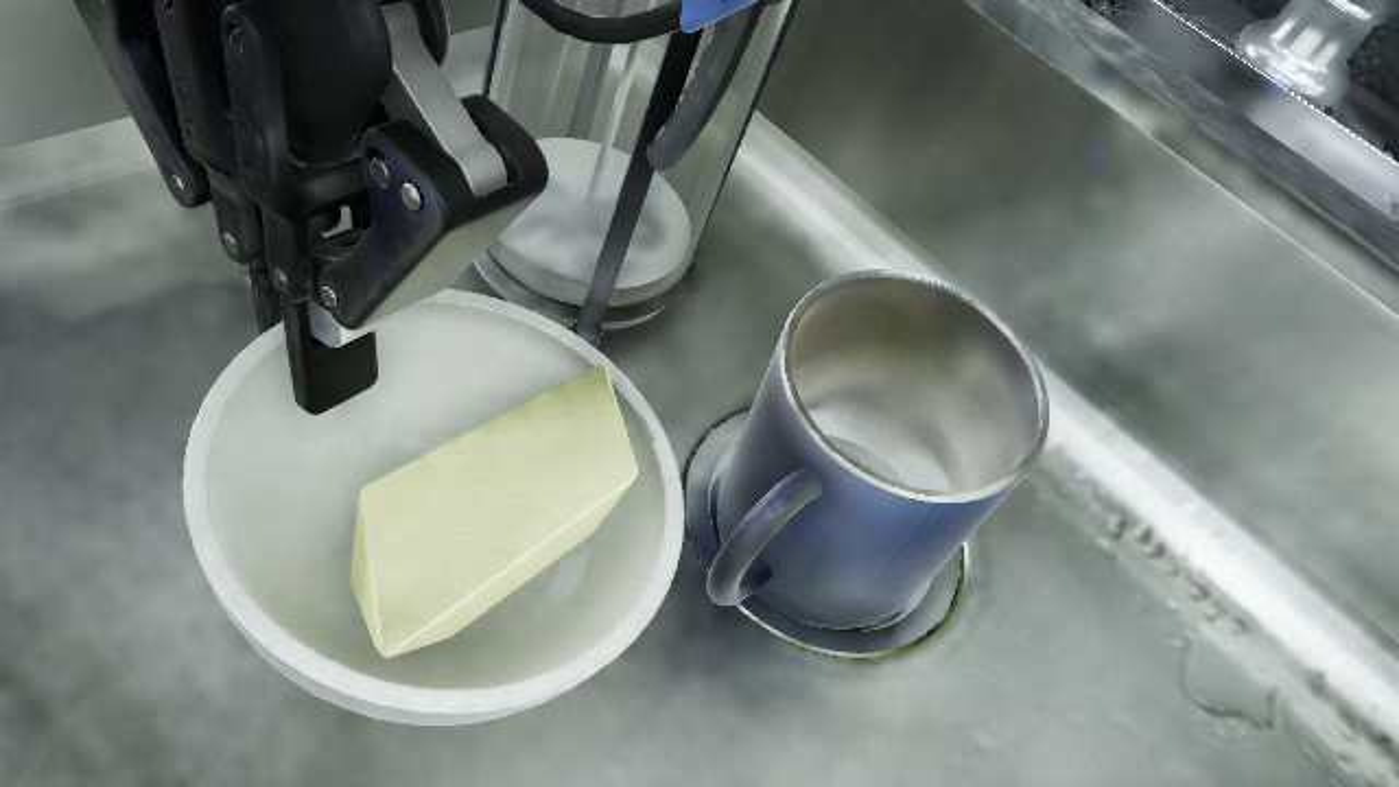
(1) Could you tell me the width of the yellow sponge at (475, 523)?
Solution: 4 cm
(2) Report the longest visible dimension of the yellow sponge at (475, 523).
Solution: Around 7 cm long.
(3) the dark blue mug at (873, 392) or the yellow sponge at (475, 523) nearer to camera
Solution: The yellow sponge, it seems.
